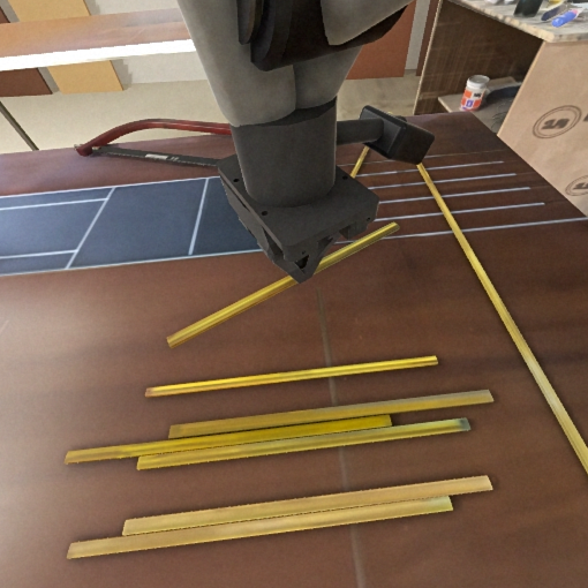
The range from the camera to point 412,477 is 0.194 m.
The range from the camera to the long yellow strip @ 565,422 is 0.198 m.
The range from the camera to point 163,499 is 0.202 m.
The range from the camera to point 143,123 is 0.529 m.
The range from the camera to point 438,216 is 0.336 m.
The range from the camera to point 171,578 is 0.180 m.
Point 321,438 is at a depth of 0.208 m.
